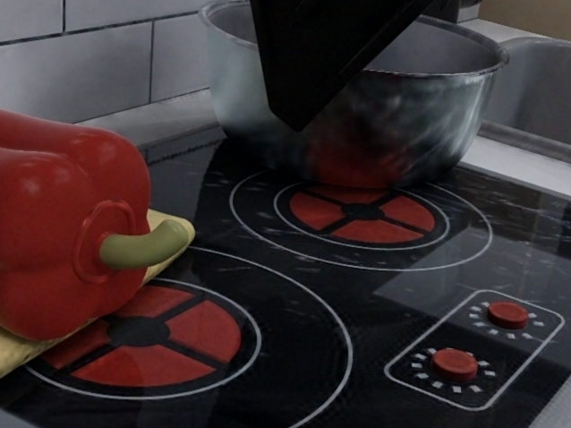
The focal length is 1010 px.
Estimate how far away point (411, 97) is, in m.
0.345
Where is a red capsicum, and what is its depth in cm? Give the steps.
Position in the image: (65, 263)
Opposite edges: (80, 125), (80, 325)
Apparent span = 325 - 125 = 200 px
Real span ≈ 4.5 cm
Depth = focal length * real span / apparent span = 1010 * 4.5 / 200 = 22.7 cm
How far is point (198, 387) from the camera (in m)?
0.236
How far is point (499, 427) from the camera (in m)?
0.242
